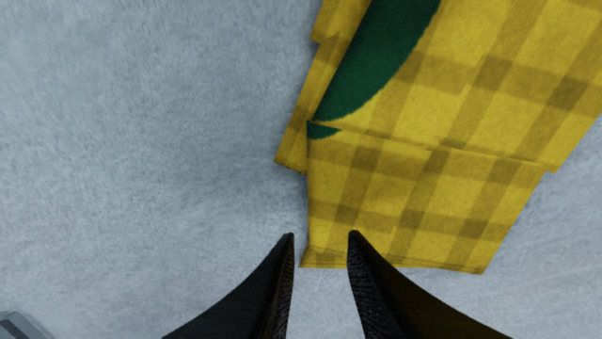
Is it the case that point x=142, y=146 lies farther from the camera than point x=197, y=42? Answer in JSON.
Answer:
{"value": true}
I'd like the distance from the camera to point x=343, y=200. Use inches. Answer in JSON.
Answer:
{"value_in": 5.4}
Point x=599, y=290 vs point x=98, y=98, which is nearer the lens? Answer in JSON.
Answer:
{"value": "point x=98, y=98"}
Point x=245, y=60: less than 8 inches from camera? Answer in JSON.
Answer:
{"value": true}
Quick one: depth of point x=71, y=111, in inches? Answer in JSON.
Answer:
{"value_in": 5.4}
